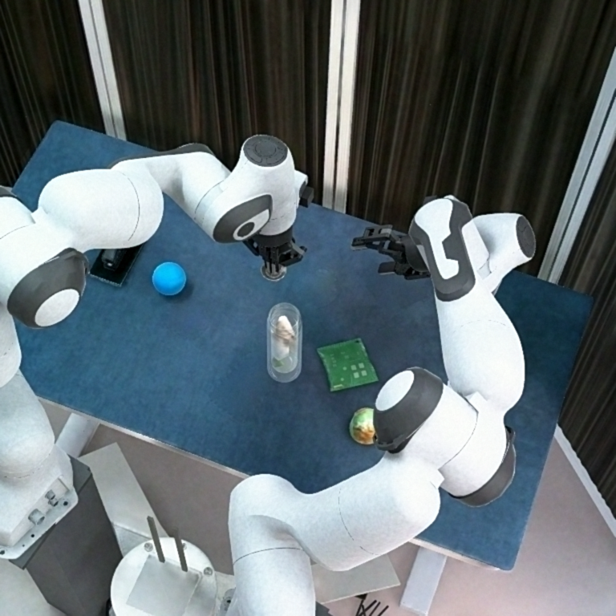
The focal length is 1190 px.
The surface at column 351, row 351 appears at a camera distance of 2.2 m.
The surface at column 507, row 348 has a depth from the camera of 1.6 m.
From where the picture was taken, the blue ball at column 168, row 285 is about 2.3 m away.
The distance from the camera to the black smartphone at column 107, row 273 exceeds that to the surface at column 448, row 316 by 0.6 m.
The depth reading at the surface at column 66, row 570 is 2.3 m.
